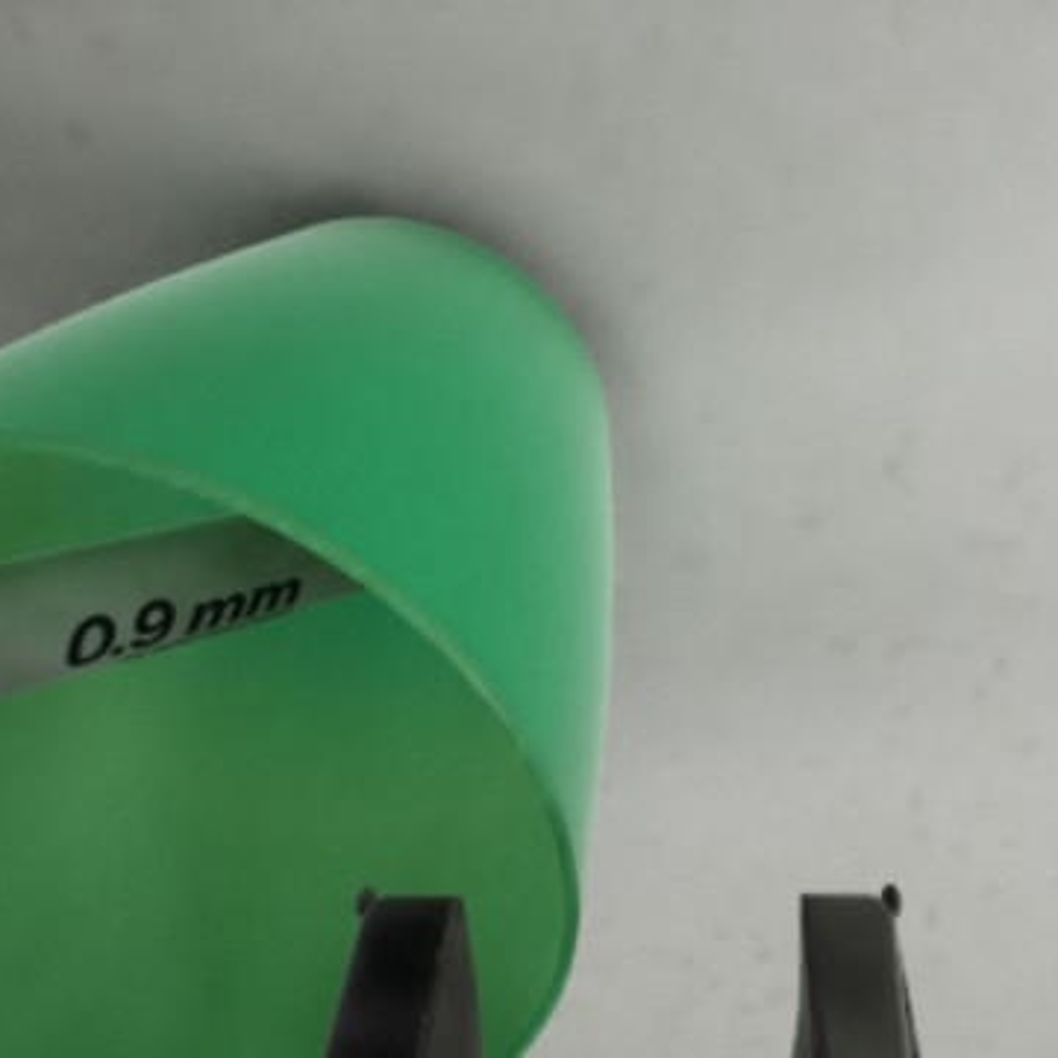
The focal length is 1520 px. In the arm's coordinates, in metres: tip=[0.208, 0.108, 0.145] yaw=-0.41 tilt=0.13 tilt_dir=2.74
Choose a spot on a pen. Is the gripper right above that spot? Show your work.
Pen: pixel (236, 556)
Going straight down, the gripper lands at: (757, 463)
Gap right in the picture ~ -0.044 m
Gap up in the picture ~ 0.014 m (as if seen from straight overhead; perspective puts the point's pixel below the landing spot)
Picture right, in the arm's axes = (cos(yaw), sin(yaw)) = (cos(-0.41), sin(-0.41)) = (0.917, -0.399)
Picture up, in the arm's axes = (-sin(yaw), cos(yaw)) = (0.399, 0.917)
Move = gap right * picture right + gap up * picture up = -0.044 * (0.917, -0.399) + 0.014 * (0.399, 0.917) = (-0.035, 0.030) m
Goal = tip + move = (0.208, 0.108) + (-0.035, 0.030) = (0.173, 0.138) m
Distance to move = sqrt((-0.035)**2 + 0.030**2) = 0.046 m
Lined up (within 0.02 m)? 0.046 >= 0.02, so no
